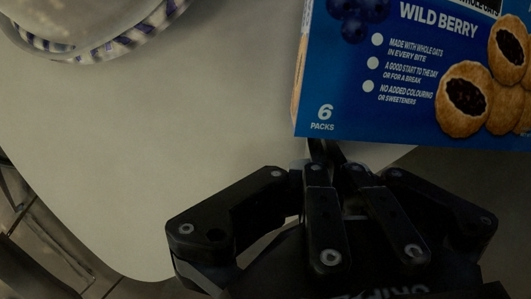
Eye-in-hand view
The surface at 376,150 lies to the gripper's right.
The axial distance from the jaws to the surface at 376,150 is 0.3 in.
